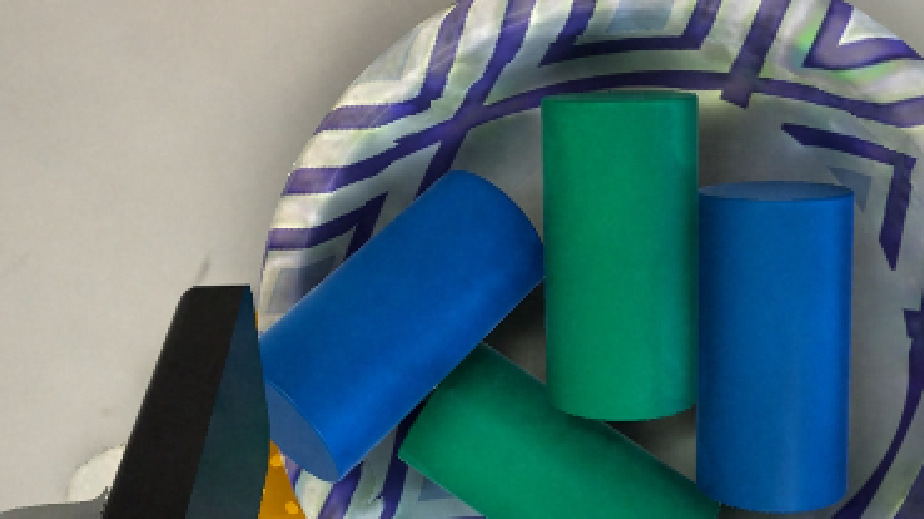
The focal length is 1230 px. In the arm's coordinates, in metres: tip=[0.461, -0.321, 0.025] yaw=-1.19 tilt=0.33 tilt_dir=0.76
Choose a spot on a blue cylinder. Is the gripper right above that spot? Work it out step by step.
Blue cylinder: at (759, 342)
Spot straight below the gripper: (625, 168)
Error right in the image ≈ 0.025 m
Error up in the image ≈ -0.032 m
Image right, in the arm's axes = (cos(yaw), sin(yaw)) = (cos(-1.19), sin(-1.19)) = (0.372, -0.928)
Image up, in the arm's axes = (-sin(yaw), cos(yaw)) = (0.928, 0.372)
Move = error right × image right + error up × image up = 0.025 × (0.372, -0.928) + (-0.032) × (0.928, 0.372) = (-0.020, -0.035) m
New position = tip + move = (0.461, -0.321) + (-0.020, -0.035) = (0.441, -0.356) m
Distance to move = √((-0.020)² + (-0.035)²) = 0.040 m
Lined up (within 0.02 m)? 0.040 ≥ 0.02, so no
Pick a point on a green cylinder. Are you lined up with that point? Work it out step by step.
Green cylinder: at (564, 480)
Spot straight below the gripper: (625, 168)
Error right in the image ≈ -0.010 m
Error up in the image ≈ -0.061 m
Image right, in the arm's axes = (cos(yaw), sin(yaw)) = (cos(-1.19), sin(-1.19)) = (0.372, -0.928)
Image up, in the arm's axes = (-sin(yaw), cos(yaw)) = (0.928, 0.372)
Move = error right × image right + error up × image up = -0.010 × (0.372, -0.928) + (-0.061) × (0.928, 0.372) = (-0.060, -0.013) m
New position = tip + move = (0.461, -0.321) + (-0.060, -0.013) = (0.401, -0.334) m
Distance to move = √((-0.060)² + (-0.013)²) = 0.061 m
Lined up (within 0.02 m)? 0.061 ≥ 0.02, so no
